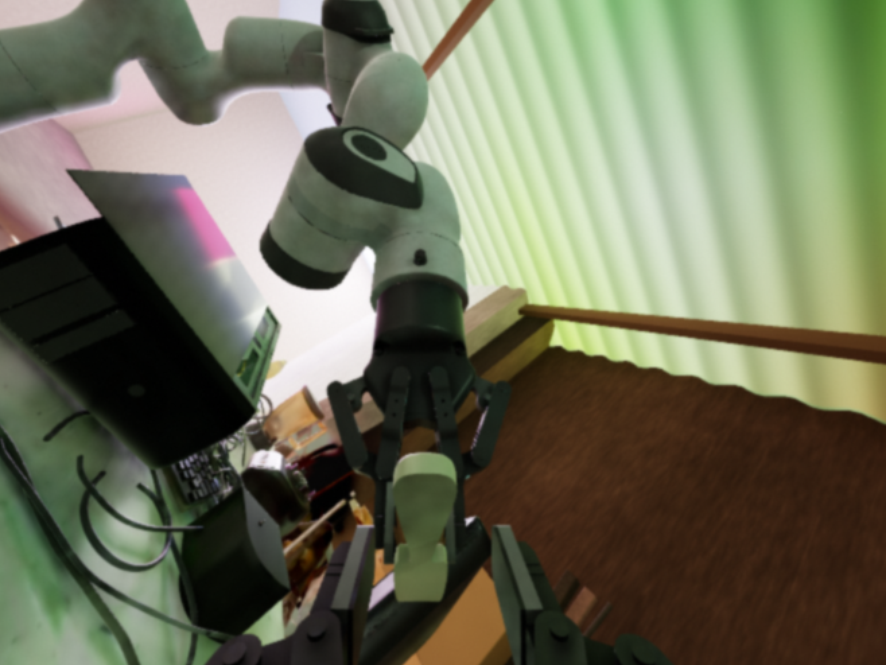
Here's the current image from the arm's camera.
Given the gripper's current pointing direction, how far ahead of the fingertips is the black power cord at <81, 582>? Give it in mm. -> ~191 mm
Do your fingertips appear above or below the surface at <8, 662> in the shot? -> Above
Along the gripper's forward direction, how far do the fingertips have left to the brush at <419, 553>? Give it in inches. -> ~1.0 in
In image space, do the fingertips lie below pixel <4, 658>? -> Nope
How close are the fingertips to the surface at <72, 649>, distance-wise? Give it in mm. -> ~412 mm
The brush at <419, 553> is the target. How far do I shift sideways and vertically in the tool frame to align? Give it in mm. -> Left by 6 mm, then down by 18 mm
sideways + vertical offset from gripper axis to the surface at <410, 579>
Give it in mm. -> Left by 11 mm, then down by 47 mm
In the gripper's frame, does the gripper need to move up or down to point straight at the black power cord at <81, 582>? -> Down
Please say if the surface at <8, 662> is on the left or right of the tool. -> Left
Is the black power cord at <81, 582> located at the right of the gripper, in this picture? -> Nope
